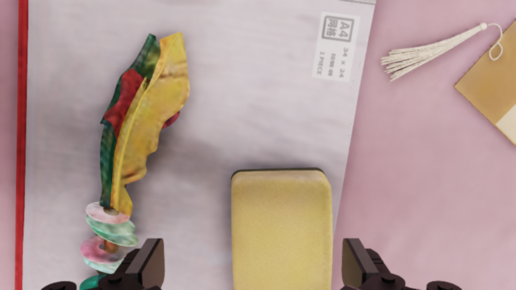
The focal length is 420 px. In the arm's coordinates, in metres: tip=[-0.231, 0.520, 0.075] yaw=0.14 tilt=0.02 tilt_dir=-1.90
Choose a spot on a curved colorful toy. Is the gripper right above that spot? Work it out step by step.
Curved colorful toy: pixel (139, 109)
Going straight down, the gripper lands at: (255, 197)
Offset right in the image ≈ -0.077 m
Offset up in the image ≈ 0.059 m
Image right, in the arm's axes = (cos(yaw), sin(yaw)) = (cos(0.14), sin(0.14)) = (0.990, 0.140)
Image up, in the arm's axes = (-sin(yaw), cos(yaw)) = (-0.140, 0.990)
Move = offset right × image right + offset up × image up = -0.077 × (0.990, 0.140) + 0.059 × (-0.140, 0.990) = (-0.084, 0.048) m
New position = tip + move = (-0.231, 0.520) + (-0.084, 0.048) = (-0.315, 0.568) m
Distance to move = √((-0.084)² + 0.048²) = 0.097 m
Lined up (within 0.02 m)? 0.097 ≥ 0.02, so no
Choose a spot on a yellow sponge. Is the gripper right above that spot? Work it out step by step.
Yellow sponge: pixel (281, 214)
Going straight down, the gripper lands at: (255, 197)
Offset right in the image ≈ 0.018 m
Offset up in the image ≈ -0.013 m
Image right, in the arm's axes = (cos(yaw), sin(yaw)) = (cos(0.14), sin(0.14)) = (0.990, 0.140)
Image up, in the arm's axes = (-sin(yaw), cos(yaw)) = (-0.140, 0.990)
Move = offset right × image right + offset up × image up = 0.018 × (0.990, 0.140) + (-0.013) × (-0.140, 0.990) = (0.020, -0.010) m
New position = tip + move = (-0.231, 0.520) + (0.020, -0.010) = (-0.211, 0.510) m
Distance to move = √(0.020² + (-0.010)²) = 0.022 m
Lined up (within 0.02 m)? 0.022 ≥ 0.02, so no
